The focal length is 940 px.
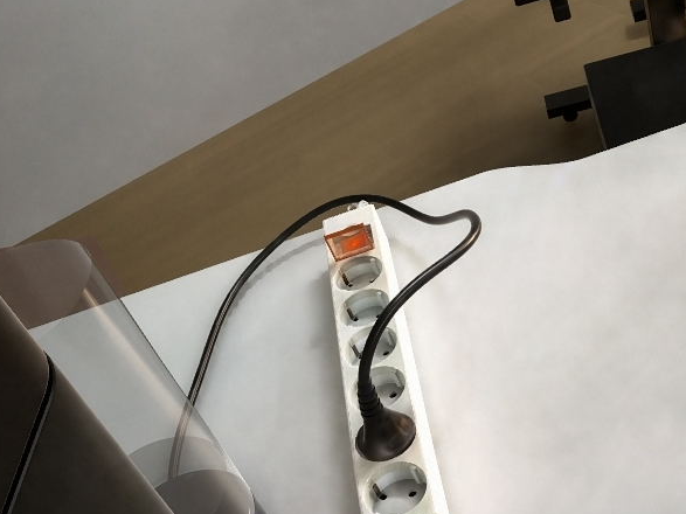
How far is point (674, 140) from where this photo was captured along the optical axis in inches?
30.52

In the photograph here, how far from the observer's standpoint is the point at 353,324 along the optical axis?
70.0 cm

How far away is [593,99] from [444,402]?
4.665 feet

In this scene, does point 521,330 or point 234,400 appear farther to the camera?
point 234,400

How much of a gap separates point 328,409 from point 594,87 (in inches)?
57.50

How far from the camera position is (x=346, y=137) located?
8.127 feet

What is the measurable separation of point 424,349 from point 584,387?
0.128 meters

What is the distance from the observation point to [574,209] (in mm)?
752

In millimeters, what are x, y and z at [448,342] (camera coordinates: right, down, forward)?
(77, 63, 687)

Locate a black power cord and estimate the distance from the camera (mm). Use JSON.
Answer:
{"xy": [385, 320], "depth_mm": 554}

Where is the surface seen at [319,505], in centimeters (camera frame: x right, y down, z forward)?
(-1.5, 16.2, 61.5)

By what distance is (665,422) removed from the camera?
0.567 m

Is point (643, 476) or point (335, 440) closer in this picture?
point (643, 476)

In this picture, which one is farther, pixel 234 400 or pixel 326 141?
pixel 326 141

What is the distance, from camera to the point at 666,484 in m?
0.535

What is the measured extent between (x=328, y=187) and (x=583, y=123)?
0.631 meters

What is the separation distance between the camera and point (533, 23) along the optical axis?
2.605 m

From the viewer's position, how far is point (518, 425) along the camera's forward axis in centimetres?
60.6
